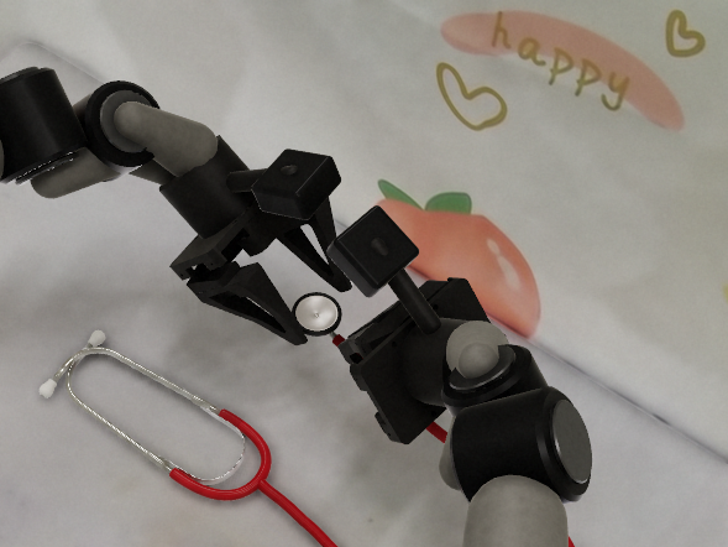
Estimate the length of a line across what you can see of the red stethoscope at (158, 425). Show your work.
Physical size ≈ 6.2 cm
Opposite edges: (141, 452), (182, 387)
Size in the image = √((182 - 141)² + (452 - 387)²) = 77 px
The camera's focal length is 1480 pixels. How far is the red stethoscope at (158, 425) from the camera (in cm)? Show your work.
Depth = focal length × physical size / size in the image = 1480 × 6.2 / 77 = 119.2 cm
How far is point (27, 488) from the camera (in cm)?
110.8
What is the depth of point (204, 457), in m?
1.113
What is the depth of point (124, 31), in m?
1.254
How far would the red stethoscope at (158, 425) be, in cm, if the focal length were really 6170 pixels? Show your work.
Depth = focal length × physical size / size in the image = 6170 × 6.2 / 77 = 496.8 cm
